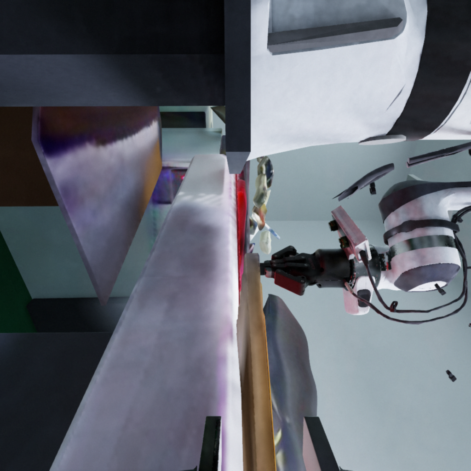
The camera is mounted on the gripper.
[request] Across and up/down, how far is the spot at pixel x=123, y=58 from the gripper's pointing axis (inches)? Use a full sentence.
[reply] The sideways and vertical offset from the gripper's axis to the spot at pixel x=123, y=58 is 3.1in to the left and 7.5in up.
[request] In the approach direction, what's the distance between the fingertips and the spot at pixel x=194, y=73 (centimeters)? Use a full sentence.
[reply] The approach depth from the fingertips to the spot at pixel x=194, y=73 is about 9.4cm.
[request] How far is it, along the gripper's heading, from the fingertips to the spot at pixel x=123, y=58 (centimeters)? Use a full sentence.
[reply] Ignoring sideways offset, the spot at pixel x=123, y=58 is ahead of the fingertips along the gripper's pointing direction by 6.8cm.
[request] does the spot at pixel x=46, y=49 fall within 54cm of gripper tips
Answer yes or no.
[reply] yes
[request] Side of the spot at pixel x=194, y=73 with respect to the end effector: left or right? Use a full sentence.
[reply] For alignment with the spot at pixel x=194, y=73, the direction of travel is left.
